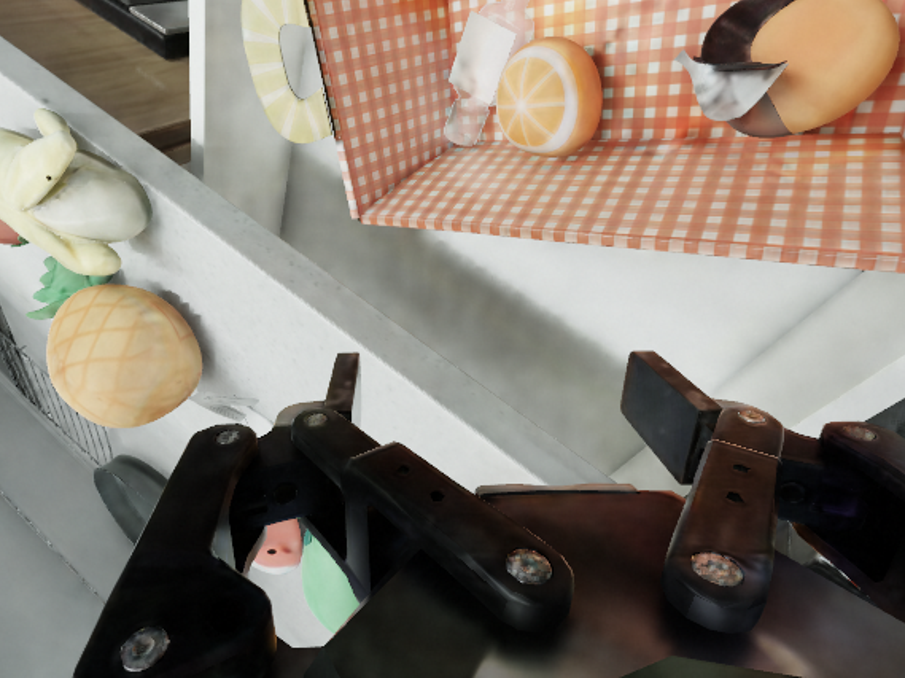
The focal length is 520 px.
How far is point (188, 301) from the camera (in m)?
0.343
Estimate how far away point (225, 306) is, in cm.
31.9
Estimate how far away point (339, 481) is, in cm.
9.8
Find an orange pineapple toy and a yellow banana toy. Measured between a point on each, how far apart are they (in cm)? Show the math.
Orange pineapple toy: at (155, 362), depth ~ 31.5 cm
Yellow banana toy: at (81, 225), depth ~ 28.6 cm
Gap in the image plane ~ 8.2 cm
Depth gap = 31.5 - 28.6 = 2.9 cm
Straight-line distance = sqrt(gap in the image plane**2 + depth gap**2) = sqrt(8.2**2 + 2.9**2) = 8.7 cm
